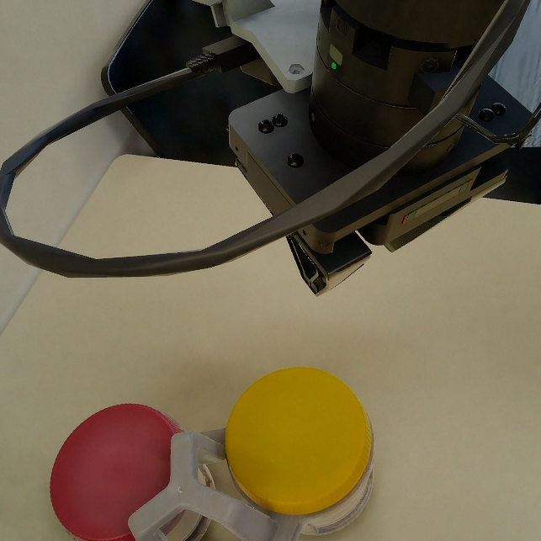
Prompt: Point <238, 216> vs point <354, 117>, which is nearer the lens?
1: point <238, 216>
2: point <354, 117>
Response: 2

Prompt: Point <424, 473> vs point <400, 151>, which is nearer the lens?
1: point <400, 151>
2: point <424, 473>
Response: 1

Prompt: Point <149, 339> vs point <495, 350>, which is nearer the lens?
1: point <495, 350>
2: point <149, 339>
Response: 1

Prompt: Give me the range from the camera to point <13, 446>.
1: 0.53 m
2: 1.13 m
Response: 1

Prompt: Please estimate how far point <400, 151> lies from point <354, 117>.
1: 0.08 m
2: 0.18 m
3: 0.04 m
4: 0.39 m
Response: 1

